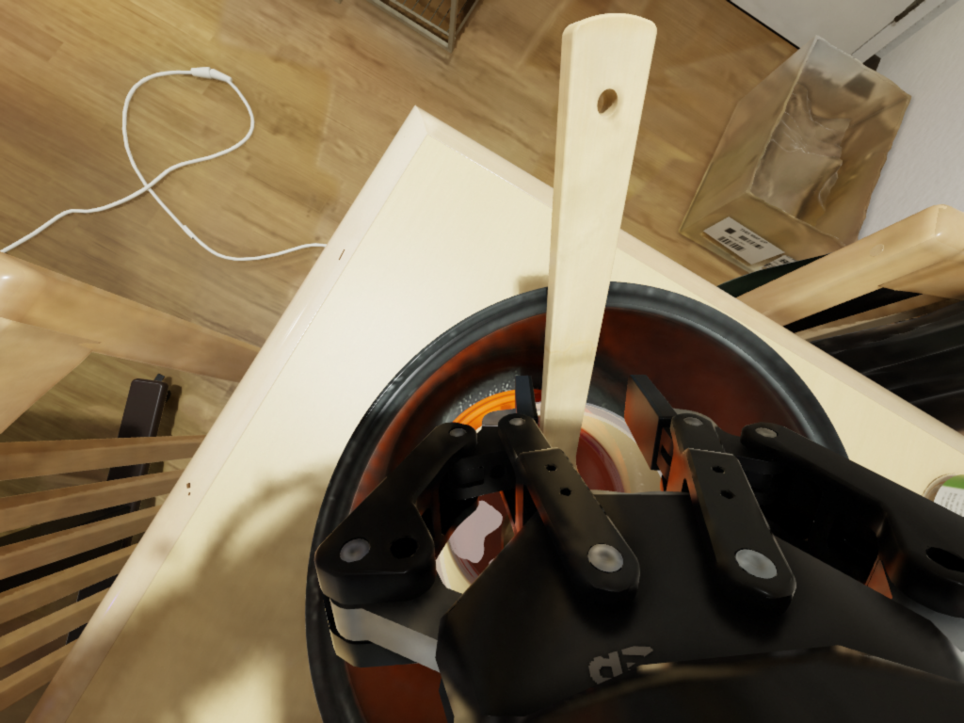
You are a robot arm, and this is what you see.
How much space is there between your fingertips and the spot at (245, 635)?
roughly 27.6 centimeters

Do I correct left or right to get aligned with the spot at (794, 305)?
right

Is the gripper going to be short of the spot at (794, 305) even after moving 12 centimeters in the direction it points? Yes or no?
yes

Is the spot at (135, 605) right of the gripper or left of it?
left

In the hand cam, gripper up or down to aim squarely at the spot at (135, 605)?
down

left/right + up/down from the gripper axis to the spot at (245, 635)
left: 19.9 centimeters; down: 19.1 centimeters

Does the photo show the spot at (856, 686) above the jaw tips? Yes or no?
no

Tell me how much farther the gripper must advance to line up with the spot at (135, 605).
roughly 1.3 centimeters

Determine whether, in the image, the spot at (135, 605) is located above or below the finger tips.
below

